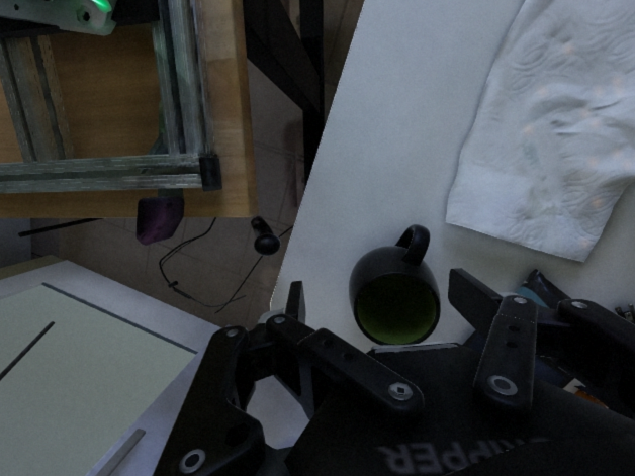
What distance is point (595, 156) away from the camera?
0.974 feet

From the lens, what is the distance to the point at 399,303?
371 mm

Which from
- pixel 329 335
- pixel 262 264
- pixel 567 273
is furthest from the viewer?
pixel 262 264

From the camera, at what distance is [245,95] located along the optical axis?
0.314 m

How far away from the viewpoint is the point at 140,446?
2.460ft

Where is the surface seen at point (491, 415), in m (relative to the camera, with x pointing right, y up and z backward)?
(0.042, -0.043, -0.065)

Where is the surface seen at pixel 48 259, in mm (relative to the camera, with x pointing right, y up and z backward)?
(-1439, -112, -1422)

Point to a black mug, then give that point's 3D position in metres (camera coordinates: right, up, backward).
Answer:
[393, 302], at (0.108, -0.091, -0.376)

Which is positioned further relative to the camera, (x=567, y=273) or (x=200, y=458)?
(x=567, y=273)

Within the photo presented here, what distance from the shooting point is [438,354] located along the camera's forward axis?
8.8cm

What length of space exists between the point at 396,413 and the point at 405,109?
34.6 centimetres

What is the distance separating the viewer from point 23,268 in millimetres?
1308

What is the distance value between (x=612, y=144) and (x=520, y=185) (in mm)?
91

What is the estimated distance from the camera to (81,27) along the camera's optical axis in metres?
0.263

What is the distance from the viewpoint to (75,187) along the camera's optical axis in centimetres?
32.7

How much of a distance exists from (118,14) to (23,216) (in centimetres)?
34.0

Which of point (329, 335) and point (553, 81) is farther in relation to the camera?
point (553, 81)

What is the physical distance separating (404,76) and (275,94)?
0.873 metres
